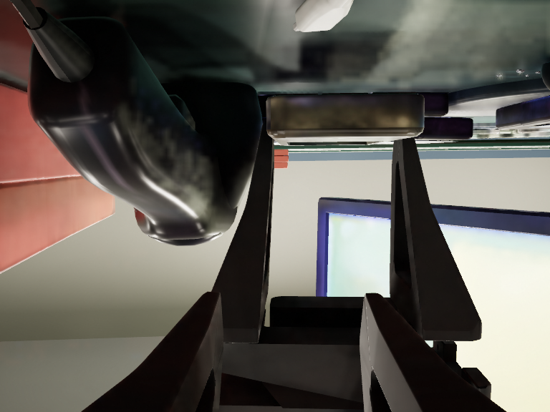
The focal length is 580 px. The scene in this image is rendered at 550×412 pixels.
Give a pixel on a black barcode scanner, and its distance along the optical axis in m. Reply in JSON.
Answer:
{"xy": [170, 189], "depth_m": 0.190}

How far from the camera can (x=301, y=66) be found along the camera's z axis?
231mm

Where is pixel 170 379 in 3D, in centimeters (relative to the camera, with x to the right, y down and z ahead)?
(-1.4, 2.3, 7.8)

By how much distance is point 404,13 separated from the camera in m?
0.145

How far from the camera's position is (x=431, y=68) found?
9.43 inches

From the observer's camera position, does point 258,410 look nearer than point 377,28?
No

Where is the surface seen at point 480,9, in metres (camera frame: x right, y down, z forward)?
(0.050, -0.048, 0.142)

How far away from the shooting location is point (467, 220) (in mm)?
391

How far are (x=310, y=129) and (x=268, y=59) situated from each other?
2.05 inches

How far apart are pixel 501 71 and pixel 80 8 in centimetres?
18.6

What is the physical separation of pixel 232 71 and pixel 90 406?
0.612ft

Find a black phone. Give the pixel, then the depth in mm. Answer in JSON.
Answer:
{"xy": [298, 117], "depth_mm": 171}

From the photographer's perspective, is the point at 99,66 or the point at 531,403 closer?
the point at 99,66

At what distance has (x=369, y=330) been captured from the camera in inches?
4.19

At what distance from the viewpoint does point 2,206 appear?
0.240m

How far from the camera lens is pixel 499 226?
0.371 meters

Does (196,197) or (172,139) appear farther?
(196,197)

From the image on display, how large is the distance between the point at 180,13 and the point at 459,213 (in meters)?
0.299

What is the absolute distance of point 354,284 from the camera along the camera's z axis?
487 millimetres
